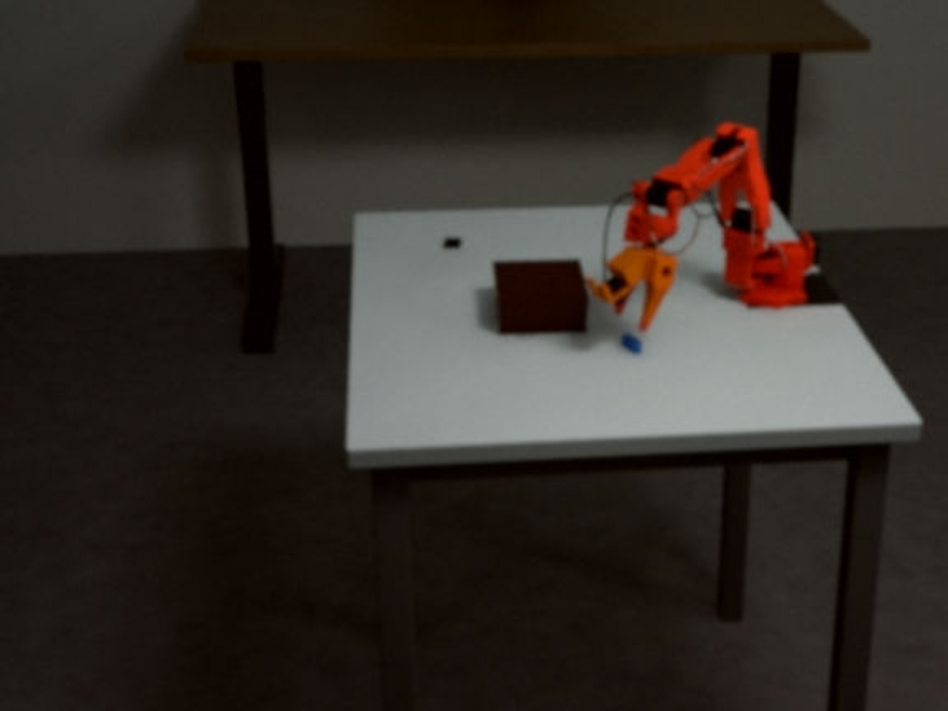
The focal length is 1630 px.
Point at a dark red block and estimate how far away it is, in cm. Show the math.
Location: (547, 306)
Endpoints: (493, 298), (588, 295)
Apparent size = sqrt((588 - 493)^2 + (298 - 295)^2) = 95 px
Physical size: about 12.0 cm
Depth = focal length * physical size / apparent size = 1630 * 12.0 / 95 = 205.9 cm
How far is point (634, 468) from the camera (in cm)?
187.7
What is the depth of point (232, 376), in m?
3.677
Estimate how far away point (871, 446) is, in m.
1.898
